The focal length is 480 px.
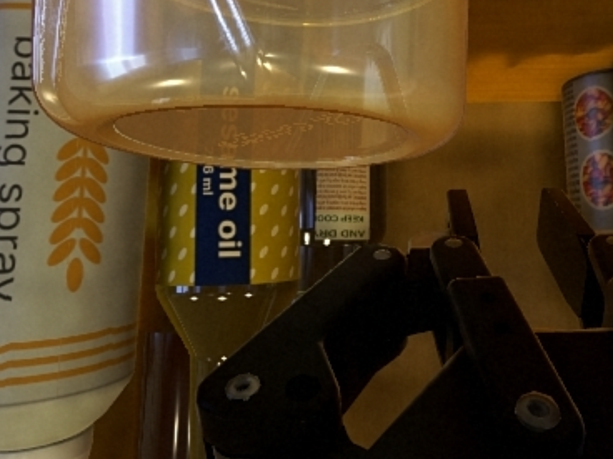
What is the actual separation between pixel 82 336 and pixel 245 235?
2.57 inches

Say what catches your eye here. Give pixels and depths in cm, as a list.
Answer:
- white spray can (84, 202): 17.3 cm

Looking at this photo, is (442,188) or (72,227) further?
(442,188)

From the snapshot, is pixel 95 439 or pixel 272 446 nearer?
pixel 272 446

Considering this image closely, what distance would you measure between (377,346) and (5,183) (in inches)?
4.89

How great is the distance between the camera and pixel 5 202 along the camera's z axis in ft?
0.547

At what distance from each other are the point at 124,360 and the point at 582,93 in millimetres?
267

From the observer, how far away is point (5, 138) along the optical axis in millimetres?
168

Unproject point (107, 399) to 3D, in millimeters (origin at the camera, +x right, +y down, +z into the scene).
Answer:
(-62, 55, 184)

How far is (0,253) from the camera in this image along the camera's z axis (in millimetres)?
166

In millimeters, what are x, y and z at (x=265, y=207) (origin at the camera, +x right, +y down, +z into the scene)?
(-14, -11, 212)

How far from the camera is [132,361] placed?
19.3 cm

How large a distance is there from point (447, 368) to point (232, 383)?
37mm

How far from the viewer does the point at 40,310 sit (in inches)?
6.60

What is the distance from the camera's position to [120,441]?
0.324 meters

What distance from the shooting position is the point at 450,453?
0.231ft

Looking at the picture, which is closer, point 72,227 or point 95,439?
point 72,227

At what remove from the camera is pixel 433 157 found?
1.094 feet
